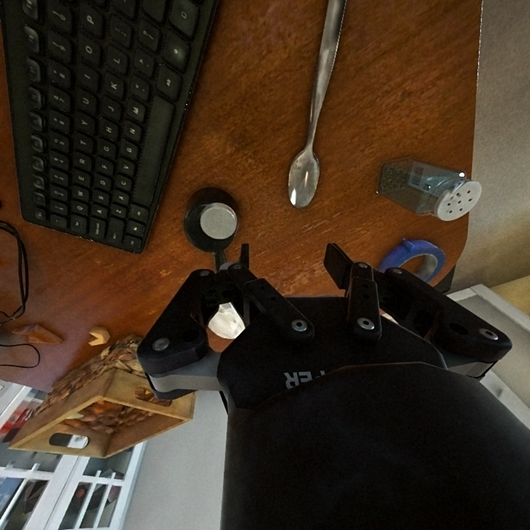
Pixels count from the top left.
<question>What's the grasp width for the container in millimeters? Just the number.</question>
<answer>62</answer>
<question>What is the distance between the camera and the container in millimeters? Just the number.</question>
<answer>192</answer>
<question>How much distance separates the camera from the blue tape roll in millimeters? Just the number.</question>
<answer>365</answer>
